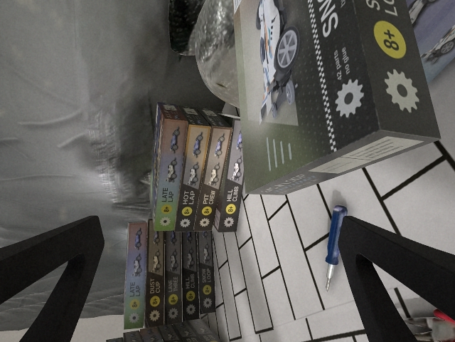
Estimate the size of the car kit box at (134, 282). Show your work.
Real span ≈ 22.9 cm
Edges: (133, 328), (137, 221)
Span in pixels = √((137 − 133)² + (328 − 221)²) = 107 px
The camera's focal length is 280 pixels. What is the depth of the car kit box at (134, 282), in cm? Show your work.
Depth = focal length × real span / span in pixels = 280 × 22.9 / 107 = 59.9 cm
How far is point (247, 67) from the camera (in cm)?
24.9
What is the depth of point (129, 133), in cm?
64.9
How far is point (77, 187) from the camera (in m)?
0.81
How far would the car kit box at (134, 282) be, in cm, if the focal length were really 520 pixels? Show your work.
Depth = focal length × real span / span in pixels = 520 × 22.9 / 107 = 111.3 cm
